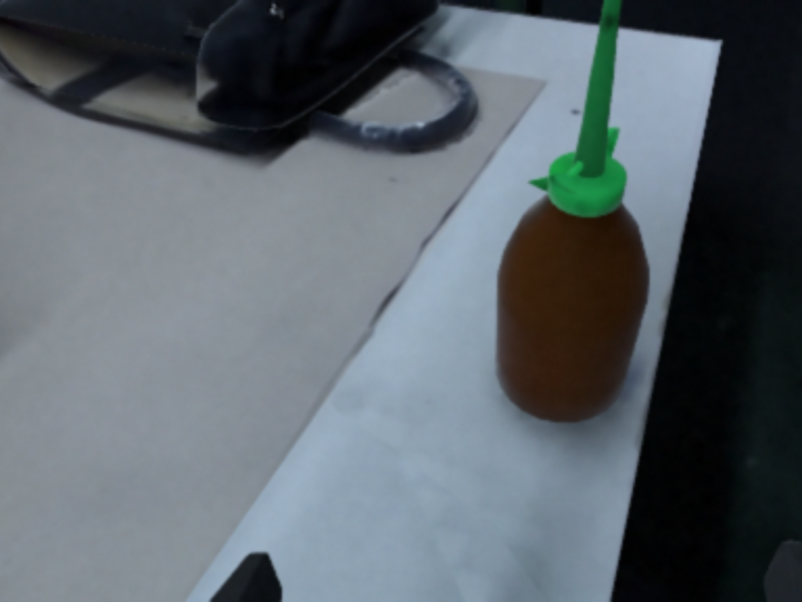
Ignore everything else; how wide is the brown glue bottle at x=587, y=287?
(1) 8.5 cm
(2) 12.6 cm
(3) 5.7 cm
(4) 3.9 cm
3

